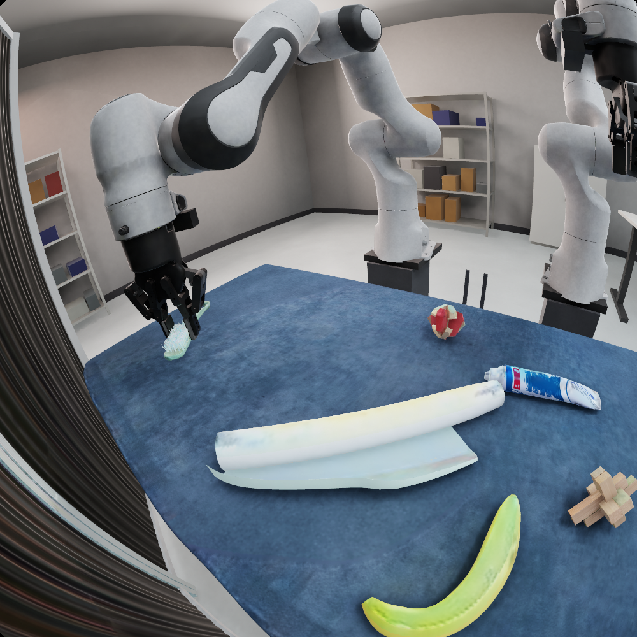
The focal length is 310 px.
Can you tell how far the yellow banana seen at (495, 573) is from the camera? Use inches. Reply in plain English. The yellow banana seen at (495, 573) is at a depth of 6.3 inches.
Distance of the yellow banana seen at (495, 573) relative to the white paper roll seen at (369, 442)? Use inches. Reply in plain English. Taking depth into account, the white paper roll seen at (369, 442) and the yellow banana seen at (495, 573) are 7.8 inches apart.
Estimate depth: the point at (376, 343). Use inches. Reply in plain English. The image puts the point at (376, 343) at a depth of 20.7 inches.
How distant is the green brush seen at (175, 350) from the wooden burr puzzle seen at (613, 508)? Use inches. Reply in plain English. From the wooden burr puzzle seen at (613, 508) to the green brush seen at (175, 350) it is 21.7 inches.
